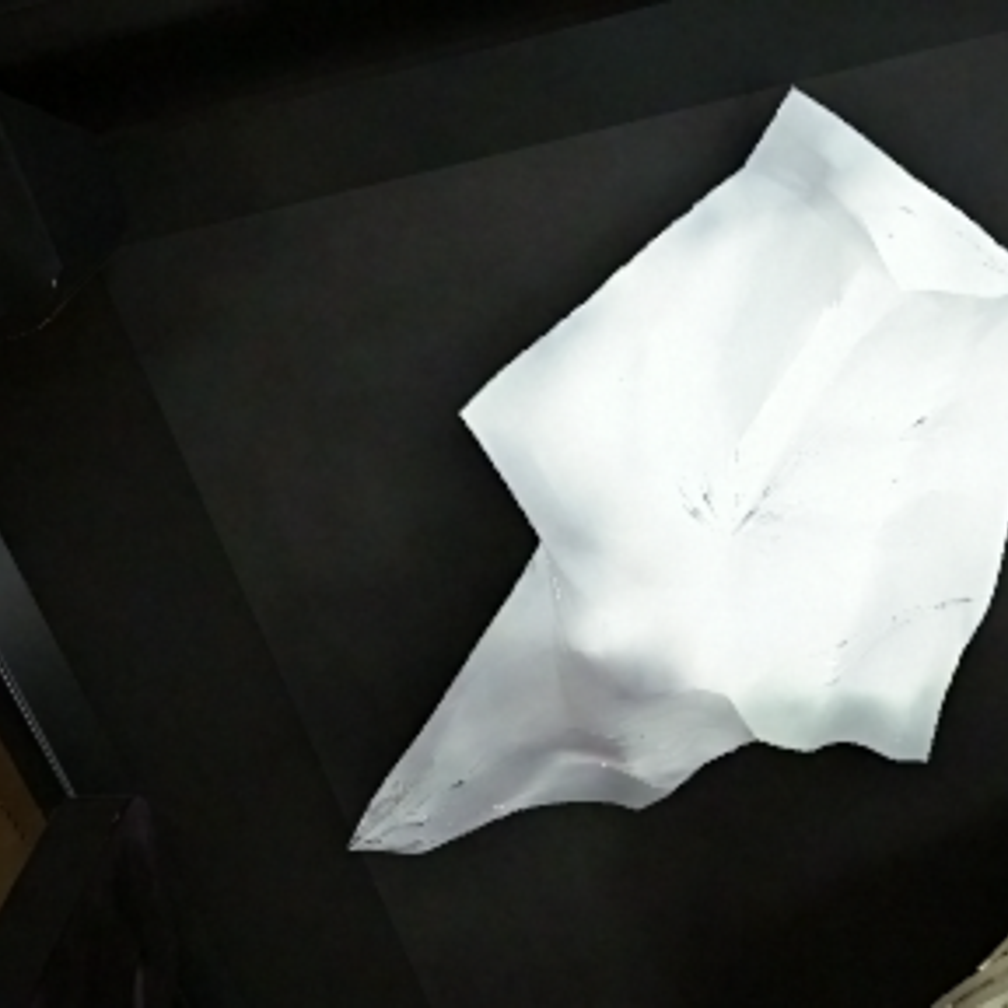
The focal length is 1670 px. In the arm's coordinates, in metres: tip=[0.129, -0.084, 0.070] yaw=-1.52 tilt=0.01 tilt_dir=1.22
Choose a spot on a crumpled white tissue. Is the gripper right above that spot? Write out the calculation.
Crumpled white tissue: at (789, 519)
Spot straight below the gripper: (684, 512)
Error right in the image ≈ 0.013 m
Error up in the image ≈ -0.006 m
Image right, in the arm's axes = (cos(yaw), sin(yaw)) = (cos(-1.52), sin(-1.52)) = (0.051, -0.999)
Image up, in the arm's axes = (-sin(yaw), cos(yaw)) = (0.999, 0.051)
Move = error right × image right + error up × image up = 0.013 × (0.051, -0.999) + (-0.006) × (0.999, 0.051) = (-0.005, -0.013) m
Target = tip + move = (0.129, -0.084) + (-0.005, -0.013) = (0.124, -0.097) m
Distance to move = √((-0.005)² + (-0.013)²) = 0.014 m
Lined up (within 0.02 m)? 0.014 < 0.02, so yes
